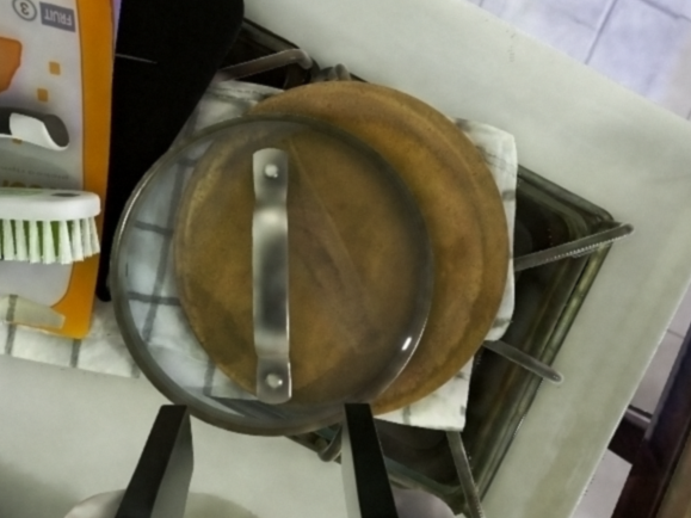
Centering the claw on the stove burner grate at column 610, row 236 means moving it 18.8 cm right and 0.4 cm up.
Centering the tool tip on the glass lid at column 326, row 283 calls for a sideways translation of 2.3 cm right.
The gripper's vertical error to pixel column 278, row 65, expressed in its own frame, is 9.8 cm up.
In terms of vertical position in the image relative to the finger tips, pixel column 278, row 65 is further up.
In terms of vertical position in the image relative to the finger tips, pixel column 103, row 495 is further down.
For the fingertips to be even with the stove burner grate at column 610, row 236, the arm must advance 15.4 cm.
